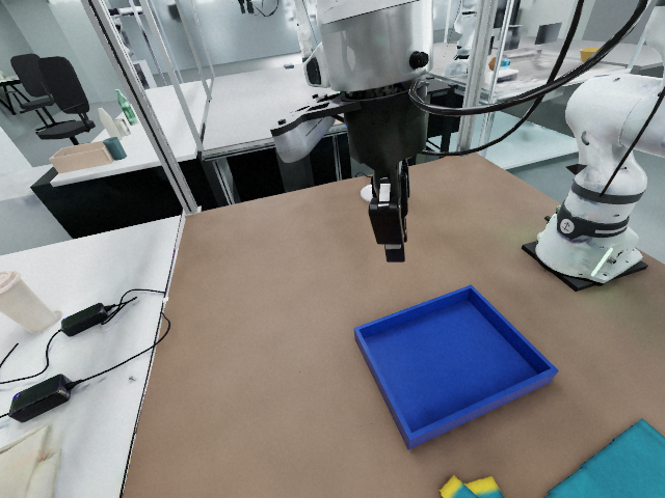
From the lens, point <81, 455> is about 21 in away.
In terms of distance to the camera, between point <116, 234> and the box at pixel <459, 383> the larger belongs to point <116, 234>.
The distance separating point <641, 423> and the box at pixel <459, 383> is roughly 10 in.
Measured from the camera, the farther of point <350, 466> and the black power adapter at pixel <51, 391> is the black power adapter at pixel <51, 391>.
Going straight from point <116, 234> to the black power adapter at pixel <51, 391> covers 25 in.
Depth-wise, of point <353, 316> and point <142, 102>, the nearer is point <353, 316>.
